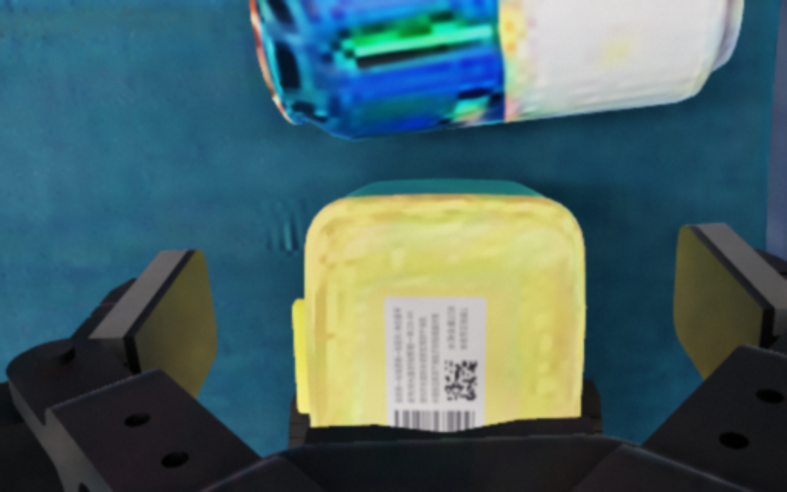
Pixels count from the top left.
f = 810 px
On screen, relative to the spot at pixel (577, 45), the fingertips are lower.
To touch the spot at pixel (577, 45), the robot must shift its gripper 32 millimetres right, 36 millimetres up and 52 millimetres forward.
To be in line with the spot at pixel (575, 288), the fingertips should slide 34 millimetres right.
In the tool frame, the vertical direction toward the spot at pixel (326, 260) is down.
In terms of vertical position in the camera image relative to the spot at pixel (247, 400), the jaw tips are further up.
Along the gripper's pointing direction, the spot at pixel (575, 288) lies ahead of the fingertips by 40 millimetres.
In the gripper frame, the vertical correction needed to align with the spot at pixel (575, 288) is 20 millimetres down.
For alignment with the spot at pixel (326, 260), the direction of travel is left.
